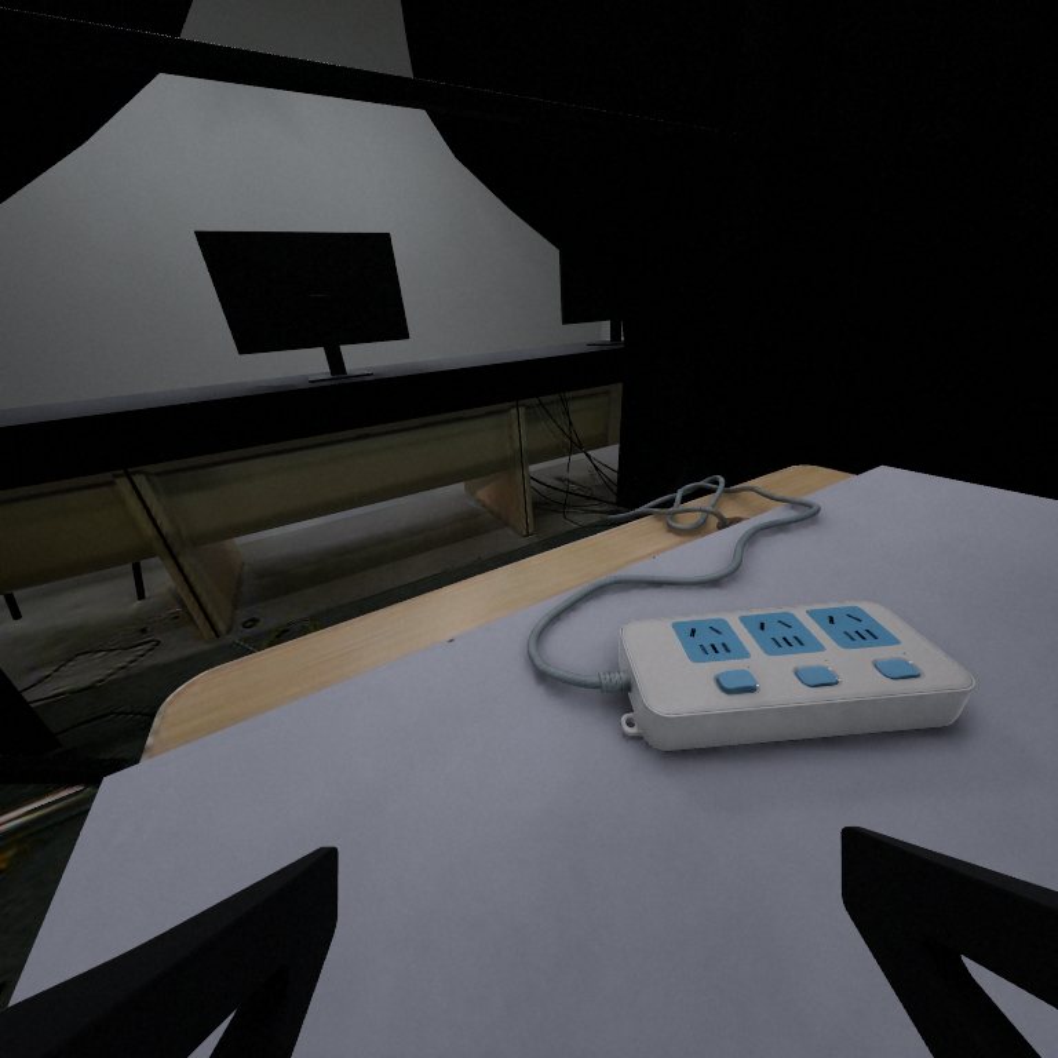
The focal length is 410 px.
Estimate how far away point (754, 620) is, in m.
0.251
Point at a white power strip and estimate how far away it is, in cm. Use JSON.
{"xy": [842, 648], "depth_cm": 22.6}
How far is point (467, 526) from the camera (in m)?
2.007
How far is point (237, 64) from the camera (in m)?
0.596
